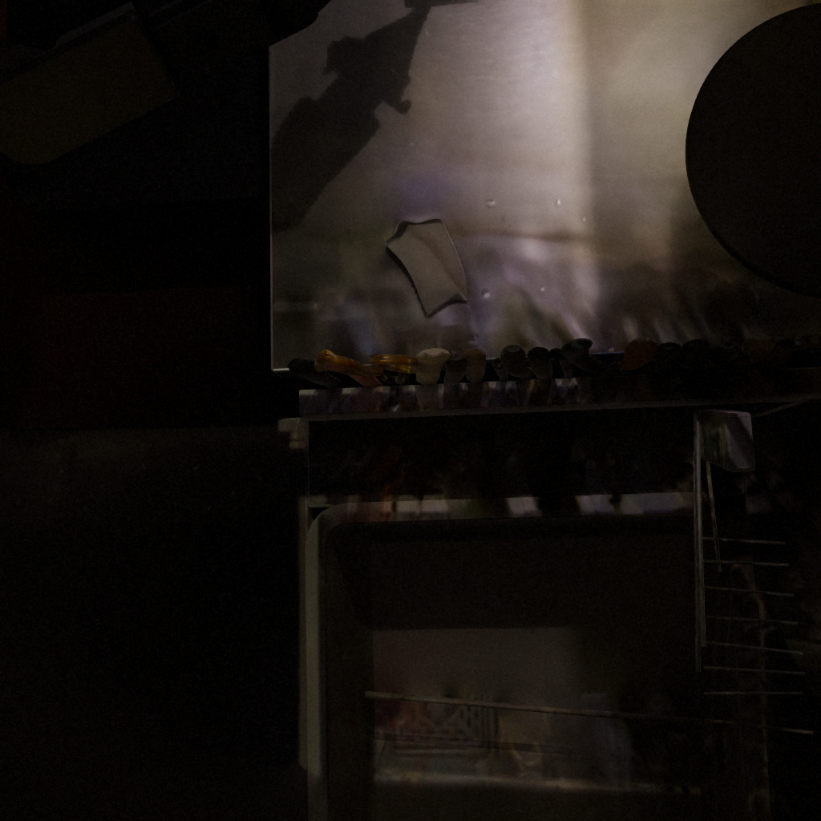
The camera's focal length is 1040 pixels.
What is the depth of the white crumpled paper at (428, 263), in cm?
119.0
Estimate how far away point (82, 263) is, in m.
2.023
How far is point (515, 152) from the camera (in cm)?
117.6
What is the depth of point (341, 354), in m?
1.169
